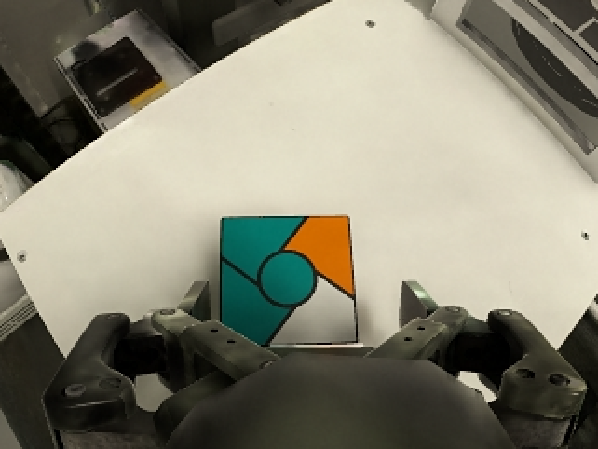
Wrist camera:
Prompt: I need to point straight at the point at (90, 207). How much left/right, how much up/down? Don't use digits.
Response: Left by thirteen centimetres; up by three centimetres

Prompt: Determine the axial distance between the fingertips and the point at (90, 207). Don't use digits.
Response: Six centimetres

Prompt: How far above or below the gripper's pointing line is the point at (421, 172) in the wrist camera image? Don't use digits.
Response: Up by five centimetres

